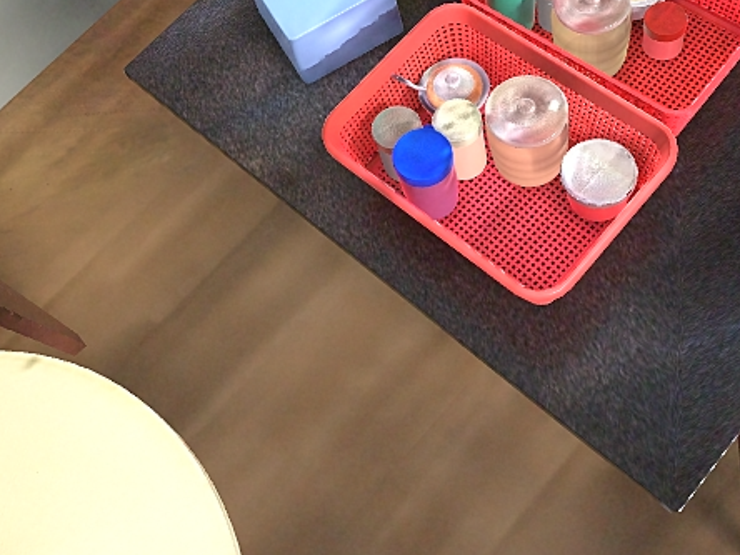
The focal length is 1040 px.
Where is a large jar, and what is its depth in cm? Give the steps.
Position in the image: (525, 150)
Edge pixels: (527, 75), (527, 186)
Size in the image = 186 - 75 = 111 px
Physical size ~ 11.7 cm
Distance = focal length * physical size / size in the image = 1040 * 11.7 / 111 = 109.6 cm
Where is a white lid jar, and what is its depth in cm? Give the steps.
Position in the image: (597, 165)
Edge pixels: (578, 214), (614, 141)
Size in the image = sqrt((614 - 578)**2 + (214 - 141)**2) = 81 px
Physical size ~ 8.1 cm
Distance = focal length * physical size / size in the image = 1040 * 8.1 / 81 = 104.0 cm
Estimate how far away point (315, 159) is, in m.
1.165
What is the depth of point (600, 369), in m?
0.998
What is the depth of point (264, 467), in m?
1.728
